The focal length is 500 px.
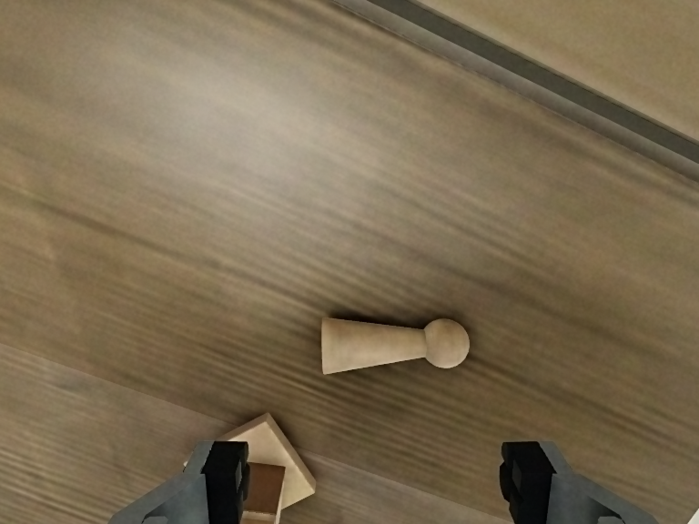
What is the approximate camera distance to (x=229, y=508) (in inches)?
5.48

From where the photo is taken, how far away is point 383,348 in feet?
0.668

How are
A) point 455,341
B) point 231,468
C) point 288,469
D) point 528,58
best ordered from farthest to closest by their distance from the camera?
point 288,469 > point 455,341 > point 231,468 > point 528,58

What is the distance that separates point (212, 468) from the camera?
138 mm

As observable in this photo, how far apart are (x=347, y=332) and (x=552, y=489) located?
0.094 metres

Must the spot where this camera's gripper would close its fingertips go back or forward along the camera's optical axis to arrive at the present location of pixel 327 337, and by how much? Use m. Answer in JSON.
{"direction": "forward", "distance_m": 0.044}

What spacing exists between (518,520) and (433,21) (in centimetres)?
13.1

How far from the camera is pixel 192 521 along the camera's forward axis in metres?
0.134

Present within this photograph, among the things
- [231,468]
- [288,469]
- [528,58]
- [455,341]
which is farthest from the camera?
[288,469]

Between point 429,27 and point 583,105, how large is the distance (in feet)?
0.090

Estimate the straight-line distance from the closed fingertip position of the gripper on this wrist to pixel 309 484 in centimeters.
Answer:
9.4

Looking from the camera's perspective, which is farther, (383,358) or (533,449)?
(383,358)

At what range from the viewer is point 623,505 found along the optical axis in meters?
0.123

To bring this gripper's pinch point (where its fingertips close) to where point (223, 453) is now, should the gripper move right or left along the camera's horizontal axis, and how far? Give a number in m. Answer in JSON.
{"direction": "left", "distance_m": 0.044}

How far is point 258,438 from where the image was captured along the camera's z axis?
0.750 feet

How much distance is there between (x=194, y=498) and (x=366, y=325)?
0.096 m

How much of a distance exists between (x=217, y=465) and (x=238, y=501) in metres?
0.012

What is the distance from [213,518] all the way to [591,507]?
0.328 feet

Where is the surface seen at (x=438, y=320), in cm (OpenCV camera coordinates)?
(3.7, 2.5, 21.1)

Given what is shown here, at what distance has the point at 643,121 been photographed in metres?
0.074

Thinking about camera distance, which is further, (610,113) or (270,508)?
(270,508)

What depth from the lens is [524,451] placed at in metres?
0.145

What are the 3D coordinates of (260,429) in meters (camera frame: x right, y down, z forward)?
(-0.040, 0.076, 0.228)

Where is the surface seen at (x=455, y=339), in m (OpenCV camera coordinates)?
(0.043, 0.031, 0.203)

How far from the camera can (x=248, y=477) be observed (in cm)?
15.3

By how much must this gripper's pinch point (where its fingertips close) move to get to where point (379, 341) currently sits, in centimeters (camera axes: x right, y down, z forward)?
(0.4, -2.9, 4.7)

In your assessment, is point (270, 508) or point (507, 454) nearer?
point (507, 454)
